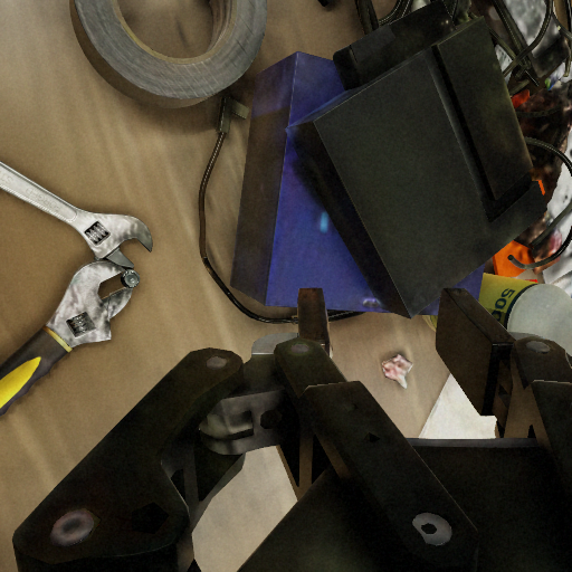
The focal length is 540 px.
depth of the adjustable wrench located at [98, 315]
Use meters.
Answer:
Around 0.400 m
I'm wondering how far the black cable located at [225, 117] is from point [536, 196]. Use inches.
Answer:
Around 9.7 in
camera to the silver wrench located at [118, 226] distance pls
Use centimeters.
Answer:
Around 39.9 cm
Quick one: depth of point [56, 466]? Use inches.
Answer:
Around 16.6 in
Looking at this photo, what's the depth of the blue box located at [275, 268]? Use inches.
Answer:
Around 14.7 in
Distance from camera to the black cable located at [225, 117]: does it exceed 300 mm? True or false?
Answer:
True
